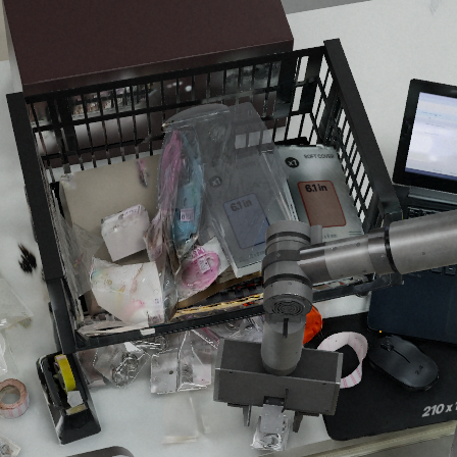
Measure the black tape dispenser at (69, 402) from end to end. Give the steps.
Actual size: about 11.7 cm
Opposite edges: (53, 353), (81, 438)
Size in pixels = sqrt((81 - 53)^2 + (438 - 353)^2) = 89 px
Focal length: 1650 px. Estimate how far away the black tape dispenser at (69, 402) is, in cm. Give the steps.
Distance from the camera = focal length * actual size / size in pixels = 1650 * 11.7 / 89 = 216.9 cm
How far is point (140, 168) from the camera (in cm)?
223.3
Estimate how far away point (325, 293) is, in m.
2.08
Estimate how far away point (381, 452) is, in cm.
223.2
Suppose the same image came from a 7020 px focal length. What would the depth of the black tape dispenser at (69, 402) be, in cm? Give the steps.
Distance from the camera = focal length * actual size / size in pixels = 7020 * 11.7 / 89 = 922.9 cm
